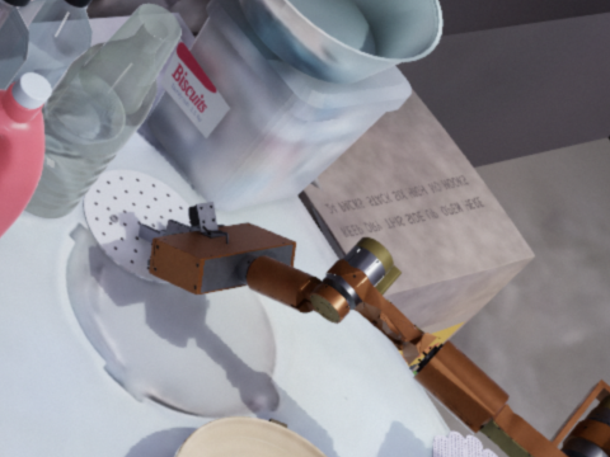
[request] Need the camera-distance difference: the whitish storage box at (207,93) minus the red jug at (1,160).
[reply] 0.33m.
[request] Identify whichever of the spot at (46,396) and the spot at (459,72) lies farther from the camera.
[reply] The spot at (459,72).
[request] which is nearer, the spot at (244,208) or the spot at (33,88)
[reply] The spot at (33,88).
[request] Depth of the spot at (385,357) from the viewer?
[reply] 2.50m.
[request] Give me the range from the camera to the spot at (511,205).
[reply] 4.14m.
